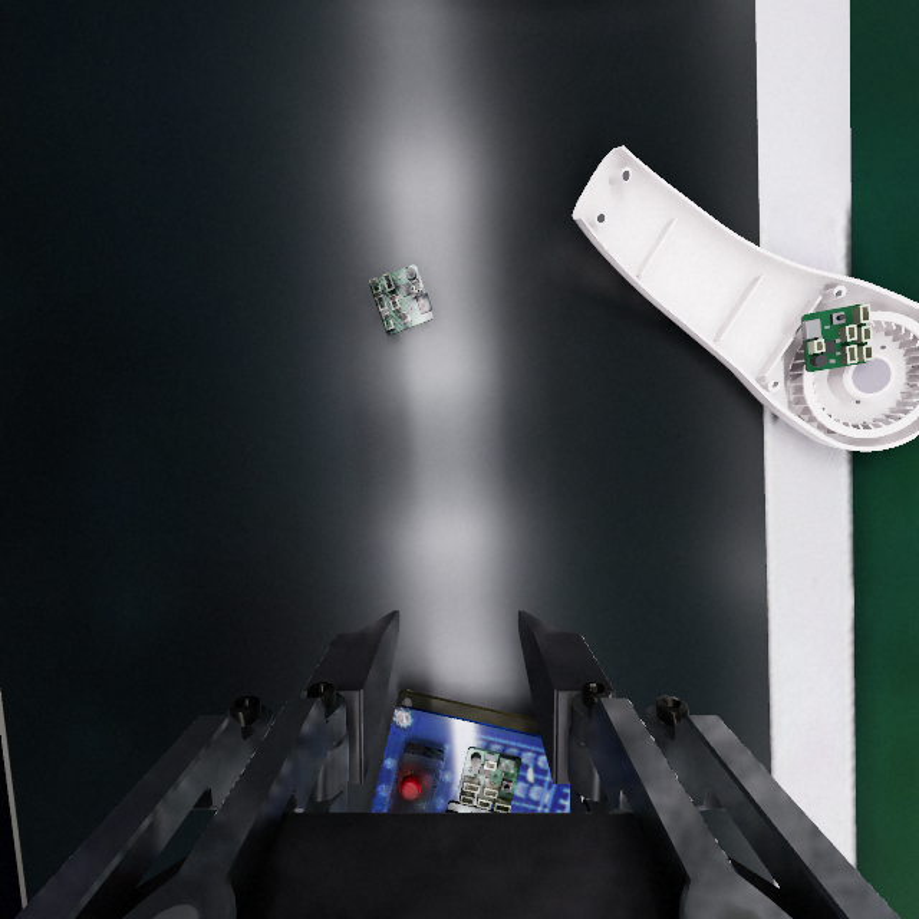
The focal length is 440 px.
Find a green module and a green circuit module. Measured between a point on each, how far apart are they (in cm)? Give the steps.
Green module: at (497, 777), depth: about 19.3 cm
Green circuit module: at (839, 345), depth: about 18.1 cm
Difference across the image: about 23.3 cm
Depth difference = 19.3 - 18.1 = 1.2 cm
Total distance = sqrt(difference across the image^2 + depth difference^2) = sqrt(23.3^2 + 1.2^2) = 23.3 cm
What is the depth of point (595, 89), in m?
0.194
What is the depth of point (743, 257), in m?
0.189
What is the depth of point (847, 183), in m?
0.197
